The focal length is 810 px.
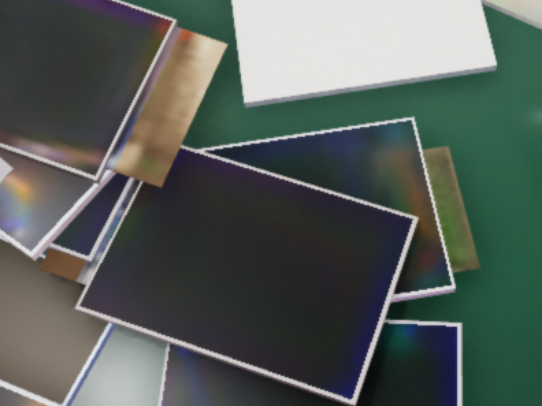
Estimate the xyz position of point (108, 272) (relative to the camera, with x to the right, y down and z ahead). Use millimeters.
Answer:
(-35, 15, 181)

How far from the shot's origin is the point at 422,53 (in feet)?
0.66

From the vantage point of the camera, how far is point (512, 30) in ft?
0.67

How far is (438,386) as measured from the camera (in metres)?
0.17

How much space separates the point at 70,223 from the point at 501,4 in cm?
12.1

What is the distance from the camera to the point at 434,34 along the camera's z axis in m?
0.20

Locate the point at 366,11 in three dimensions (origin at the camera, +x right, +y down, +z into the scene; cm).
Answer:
(2.4, -4.9, 20.6)

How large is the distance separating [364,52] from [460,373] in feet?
0.27

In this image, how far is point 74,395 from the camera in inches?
7.01

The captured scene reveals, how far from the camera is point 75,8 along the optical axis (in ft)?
0.66

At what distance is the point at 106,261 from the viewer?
18.2 centimetres

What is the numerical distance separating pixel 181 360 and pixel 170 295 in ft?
0.05

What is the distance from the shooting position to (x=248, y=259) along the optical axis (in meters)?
0.18

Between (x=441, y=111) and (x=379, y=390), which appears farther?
(x=441, y=111)

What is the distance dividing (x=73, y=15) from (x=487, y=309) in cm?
12.0

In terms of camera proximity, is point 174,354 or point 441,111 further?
point 441,111
